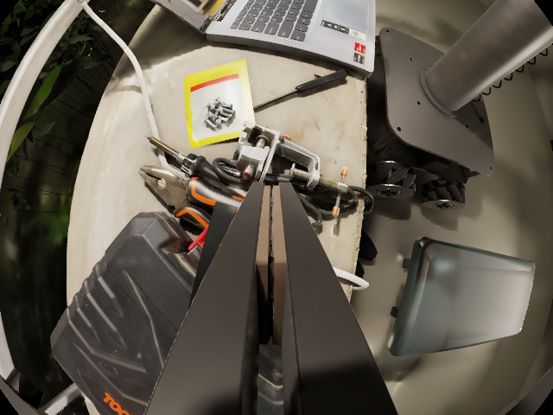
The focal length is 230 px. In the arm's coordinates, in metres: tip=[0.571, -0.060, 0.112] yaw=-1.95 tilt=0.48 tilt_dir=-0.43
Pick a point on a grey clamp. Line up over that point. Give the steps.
Grey clamp: pixel (253, 162)
Going straight down, the gripper lands at: (267, 225)
Offset right in the picture: about -0.013 m
Offset up in the picture: about 0.053 m
Picture right, in the arm's axes = (cos(yaw), sin(yaw)) = (cos(-1.95), sin(-1.95)) = (-0.370, -0.929)
Picture up, in the arm's axes = (-sin(yaw), cos(yaw)) = (0.929, -0.370)
Move = offset right * picture right + offset up * picture up = -0.013 * (-0.370, -0.929) + 0.053 * (0.929, -0.370) = (0.054, -0.008) m
Goal = tip + move = (0.571, -0.060) + (0.054, -0.008) = (0.625, -0.068) m
Length of the move = sqrt(0.054^2 + (-0.008)^2) = 0.055 m
Lined up before the move (within 0.02 m)? 0.055 >= 0.02, so no
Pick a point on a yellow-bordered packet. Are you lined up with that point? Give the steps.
Yellow-bordered packet: pixel (212, 121)
Going straight down, the gripper lands at: (267, 225)
Offset right in the picture: about -0.065 m
Offset up in the picture: about 0.116 m
Picture right, in the arm's axes = (cos(yaw), sin(yaw)) = (cos(-1.95), sin(-1.95)) = (-0.370, -0.929)
Picture up, in the arm's axes = (-sin(yaw), cos(yaw)) = (0.929, -0.370)
Move = offset right * picture right + offset up * picture up = -0.065 * (-0.370, -0.929) + 0.116 * (0.929, -0.370) = (0.132, 0.017) m
Goal = tip + move = (0.571, -0.060) + (0.132, 0.017) = (0.703, -0.043) m
Length of the move = sqrt(0.132^2 + 0.017^2) = 0.133 m
Lined up (within 0.02 m)? 0.133 >= 0.02, so no
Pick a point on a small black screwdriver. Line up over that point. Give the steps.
Small black screwdriver: pixel (314, 84)
Going straight down, the gripper lands at: (267, 225)
Offset right in the picture: about 0.053 m
Offset up in the picture: about 0.169 m
Picture right, in the arm's axes = (cos(yaw), sin(yaw)) = (cos(-1.95), sin(-1.95)) = (-0.370, -0.929)
Picture up, in the arm's axes = (-sin(yaw), cos(yaw)) = (0.929, -0.370)
Move = offset right * picture right + offset up * picture up = 0.053 * (-0.370, -0.929) + 0.169 * (0.929, -0.370) = (0.137, -0.112) m
Goal = tip + move = (0.571, -0.060) + (0.137, -0.112) = (0.708, -0.172) m
Length of the move = sqrt(0.137^2 + (-0.112)^2) = 0.177 m
Lined up before the move (within 0.02 m)? 0.177 >= 0.02, so no
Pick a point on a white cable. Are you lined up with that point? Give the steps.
White cable: pixel (149, 112)
Going straight down, the gripper lands at: (267, 225)
Offset right in the picture: about -0.145 m
Offset up in the picture: about 0.129 m
Picture right, in the arm's axes = (cos(yaw), sin(yaw)) = (cos(-1.95), sin(-1.95)) = (-0.370, -0.929)
Picture up, in the arm's axes = (-sin(yaw), cos(yaw)) = (0.929, -0.370)
Move = offset right * picture right + offset up * picture up = -0.145 * (-0.370, -0.929) + 0.129 * (0.929, -0.370) = (0.173, 0.087) m
Goal = tip + move = (0.571, -0.060) + (0.173, 0.087) = (0.744, 0.027) m
Length of the move = sqrt(0.173^2 + 0.087^2) = 0.194 m
Lined up (within 0.02 m)? 0.194 >= 0.02, so no
